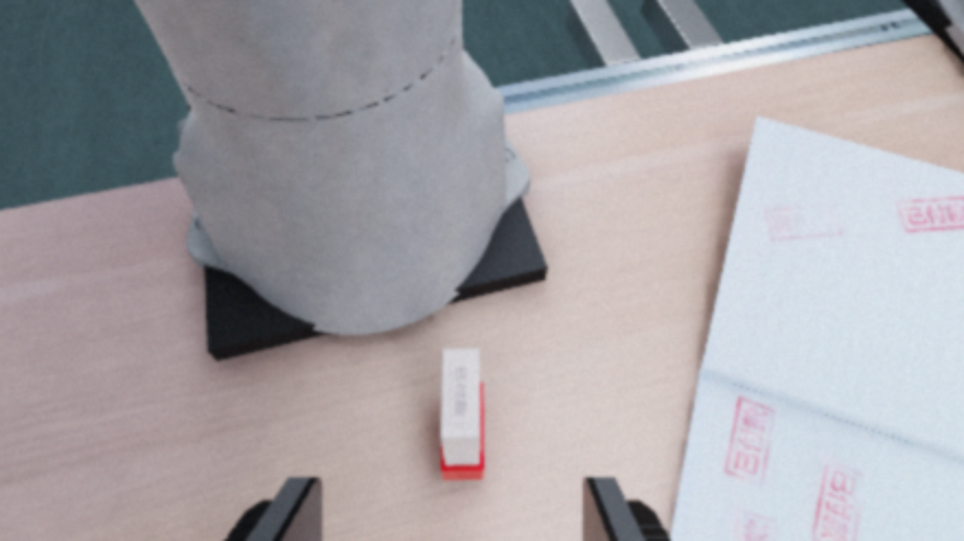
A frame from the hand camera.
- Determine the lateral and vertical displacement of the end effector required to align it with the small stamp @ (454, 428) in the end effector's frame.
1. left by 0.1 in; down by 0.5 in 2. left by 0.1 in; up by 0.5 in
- 1
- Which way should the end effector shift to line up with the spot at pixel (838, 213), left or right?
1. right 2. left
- 1
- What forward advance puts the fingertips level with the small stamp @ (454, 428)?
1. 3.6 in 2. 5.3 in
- 1
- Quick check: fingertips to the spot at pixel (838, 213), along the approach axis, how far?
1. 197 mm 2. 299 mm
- 1
